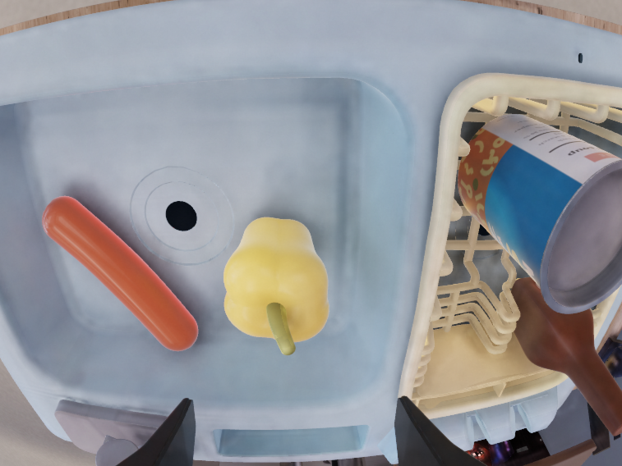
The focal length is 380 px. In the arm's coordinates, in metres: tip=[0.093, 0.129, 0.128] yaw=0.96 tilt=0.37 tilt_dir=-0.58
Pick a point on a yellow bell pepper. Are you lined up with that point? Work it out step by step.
Yellow bell pepper: pixel (273, 296)
Going straight down, the gripper lands at: (291, 309)
Error right in the image ≈ -0.007 m
Error up in the image ≈ 0.006 m
Image right, in the arm's axes = (cos(yaw), sin(yaw)) = (cos(0.96), sin(0.96)) = (0.574, 0.819)
Image up, in the arm's axes = (-sin(yaw), cos(yaw)) = (-0.819, 0.574)
Move = error right × image right + error up × image up = -0.007 × (0.574, 0.819) + 0.006 × (-0.819, 0.574) = (-0.009, -0.002) m
New position = tip + move = (0.093, 0.129) + (-0.009, -0.002) = (0.084, 0.127) m
Distance to move = √((-0.009)² + (-0.002)²) = 0.009 m
Lined up (within 0.02 m)? 0.009 < 0.02, so yes
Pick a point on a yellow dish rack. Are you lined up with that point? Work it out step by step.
Yellow dish rack: pixel (472, 366)
Going straight down, the gripper lands at: (291, 309)
Error right in the image ≈ 0.106 m
Error up in the image ≈ -0.061 m
Image right, in the arm's axes = (cos(yaw), sin(yaw)) = (cos(0.96), sin(0.96)) = (0.574, 0.819)
Image up, in the arm's axes = (-sin(yaw), cos(yaw)) = (-0.819, 0.574)
Move = error right × image right + error up × image up = 0.106 × (0.574, 0.819) + (-0.061) × (-0.819, 0.574) = (0.111, 0.052) m
New position = tip + move = (0.093, 0.129) + (0.111, 0.052) = (0.204, 0.181) m
Distance to move = √(0.111² + 0.052²) = 0.123 m
Lined up (within 0.02 m)? 0.123 ≥ 0.02, so no
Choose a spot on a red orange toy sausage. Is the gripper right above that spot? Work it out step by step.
Red orange toy sausage: pixel (154, 295)
Going straight down, the gripper lands at: (291, 309)
Error right in the image ≈ -0.073 m
Error up in the image ≈ -0.023 m, ignoring height (the point only appears above the landing spot because of the viewpoint)
Image right, in the arm's axes = (cos(yaw), sin(yaw)) = (cos(0.96), sin(0.96)) = (0.574, 0.819)
Image up, in the arm's axes = (-sin(yaw), cos(yaw)) = (-0.819, 0.574)
Move = error right × image right + error up × image up = -0.073 × (0.574, 0.819) + (-0.023) × (-0.819, 0.574) = (-0.023, -0.073) m
New position = tip + move = (0.093, 0.129) + (-0.023, -0.073) = (0.070, 0.056) m
Distance to move = √((-0.023)² + (-0.073)²) = 0.077 m
Lined up (within 0.02 m)? 0.077 ≥ 0.02, so no
